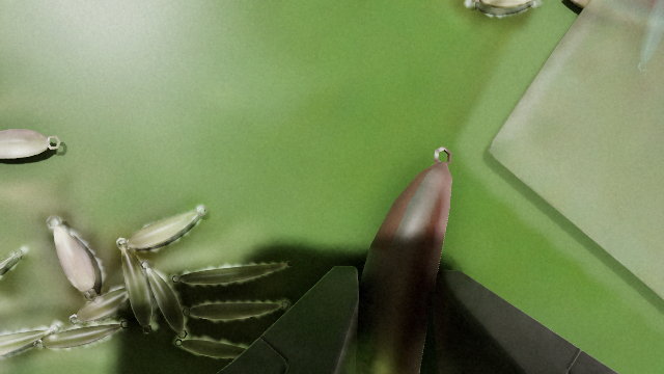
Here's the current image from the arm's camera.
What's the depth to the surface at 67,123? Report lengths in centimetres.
11.3 centimetres.

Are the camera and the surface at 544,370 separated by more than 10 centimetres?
No

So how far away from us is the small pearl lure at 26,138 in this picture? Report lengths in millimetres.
Somewhere near 107 millimetres.

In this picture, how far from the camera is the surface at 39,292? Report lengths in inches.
Somewhere near 4.4 inches.

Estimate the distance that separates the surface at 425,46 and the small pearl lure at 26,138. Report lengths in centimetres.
That's roughly 7.9 centimetres.

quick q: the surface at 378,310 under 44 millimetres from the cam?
No

